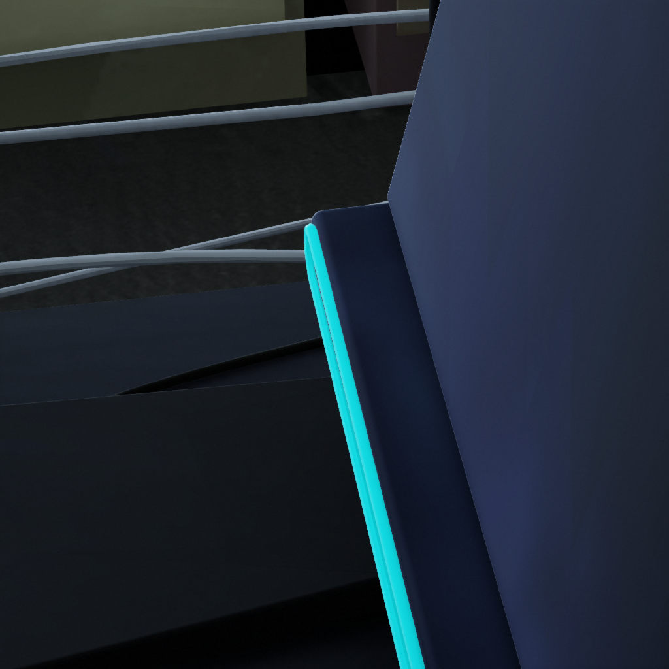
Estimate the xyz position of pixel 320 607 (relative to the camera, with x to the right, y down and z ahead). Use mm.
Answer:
(-5, 105, 1045)

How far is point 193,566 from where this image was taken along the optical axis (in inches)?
41.48

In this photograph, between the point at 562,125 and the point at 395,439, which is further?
the point at 395,439

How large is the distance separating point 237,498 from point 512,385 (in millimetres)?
236

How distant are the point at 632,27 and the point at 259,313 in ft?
1.425

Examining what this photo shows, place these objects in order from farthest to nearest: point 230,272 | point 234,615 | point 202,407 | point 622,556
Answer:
point 230,272 > point 202,407 > point 234,615 > point 622,556

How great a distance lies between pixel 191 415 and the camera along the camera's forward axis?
112.3cm

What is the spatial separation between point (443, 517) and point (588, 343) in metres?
0.119

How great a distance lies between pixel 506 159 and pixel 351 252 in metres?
0.132

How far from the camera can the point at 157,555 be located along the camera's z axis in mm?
1059

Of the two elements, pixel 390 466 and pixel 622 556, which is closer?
pixel 622 556

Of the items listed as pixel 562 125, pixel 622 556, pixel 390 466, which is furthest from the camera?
pixel 390 466

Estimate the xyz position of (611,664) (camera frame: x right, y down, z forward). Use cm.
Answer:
(7.9, 9.4, 76.9)

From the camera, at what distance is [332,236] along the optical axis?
3.359 ft

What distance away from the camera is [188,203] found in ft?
8.245

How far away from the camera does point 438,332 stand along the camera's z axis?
95.8 centimetres

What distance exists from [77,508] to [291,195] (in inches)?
57.19

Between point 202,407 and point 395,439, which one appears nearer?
point 395,439

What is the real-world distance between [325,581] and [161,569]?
0.064 meters

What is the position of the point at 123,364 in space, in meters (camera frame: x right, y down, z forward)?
(-0.091, 0.013, 1.174)

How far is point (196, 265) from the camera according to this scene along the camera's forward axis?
2.440m

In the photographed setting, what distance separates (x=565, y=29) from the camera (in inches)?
33.40

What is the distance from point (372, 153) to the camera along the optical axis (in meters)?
2.568
